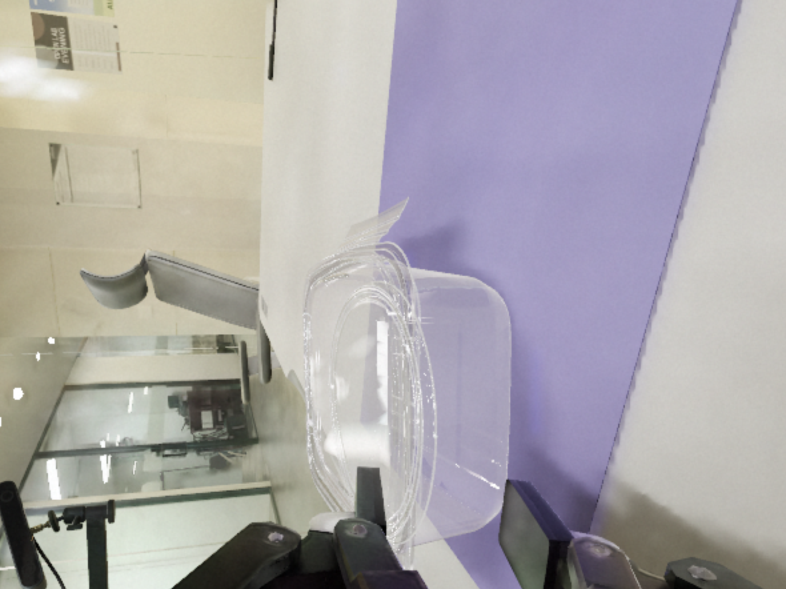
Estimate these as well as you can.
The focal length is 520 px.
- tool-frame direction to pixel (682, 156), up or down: up
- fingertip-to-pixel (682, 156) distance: 129 millimetres
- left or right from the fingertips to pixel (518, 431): right
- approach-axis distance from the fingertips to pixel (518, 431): 81 millimetres
